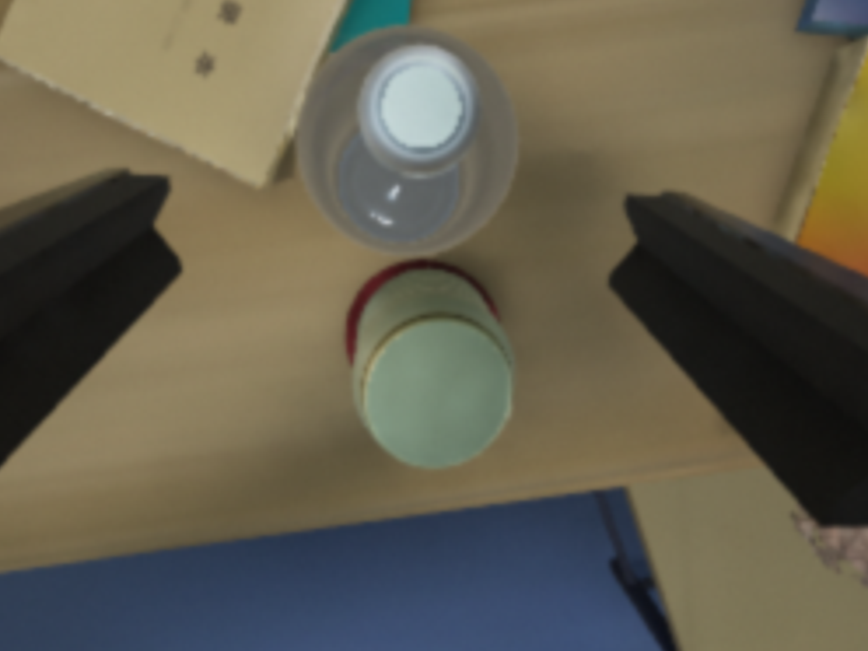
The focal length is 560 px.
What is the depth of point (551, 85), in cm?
32.0
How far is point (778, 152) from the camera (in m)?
0.332
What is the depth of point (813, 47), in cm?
32.5
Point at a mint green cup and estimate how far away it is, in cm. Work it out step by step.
Pixel: (467, 362)
Edge pixels: (354, 369), (514, 369)
Size in the image = 514 - 354 = 160 px
Physical size: about 6.4 cm
Distance = focal length * physical size / size in the image = 560 * 6.4 / 160 = 22.4 cm
